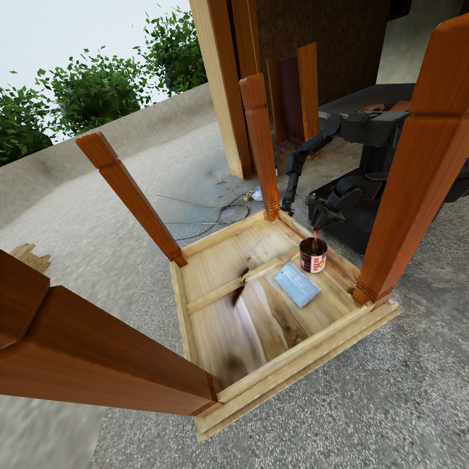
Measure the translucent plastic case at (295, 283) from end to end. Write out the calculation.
True span ≈ 17.6 cm
Edges: (281, 269), (311, 299)
Span in the image = √((311 − 281)² + (299 − 269)²) = 42 px
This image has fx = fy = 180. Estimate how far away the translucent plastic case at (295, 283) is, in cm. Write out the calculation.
Distance from the camera = focal length × true span ÷ span in the image = 180 × 17.6 ÷ 42 = 75.4 cm
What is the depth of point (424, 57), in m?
0.247
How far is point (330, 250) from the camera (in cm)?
77.3
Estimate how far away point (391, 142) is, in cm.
83.8
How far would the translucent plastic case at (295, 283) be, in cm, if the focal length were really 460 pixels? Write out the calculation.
Distance from the camera = focal length × true span ÷ span in the image = 460 × 17.6 ÷ 42 = 192.8 cm
